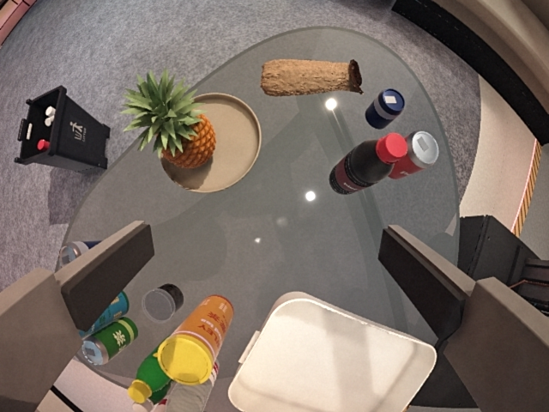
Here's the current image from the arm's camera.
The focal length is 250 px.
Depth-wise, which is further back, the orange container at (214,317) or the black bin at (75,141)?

black bin

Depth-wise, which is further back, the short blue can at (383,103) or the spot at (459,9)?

spot at (459,9)

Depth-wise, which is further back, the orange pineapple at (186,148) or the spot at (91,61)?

spot at (91,61)

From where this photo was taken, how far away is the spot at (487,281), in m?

0.036

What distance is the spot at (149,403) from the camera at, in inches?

10.5

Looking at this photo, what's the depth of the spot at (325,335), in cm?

42.7

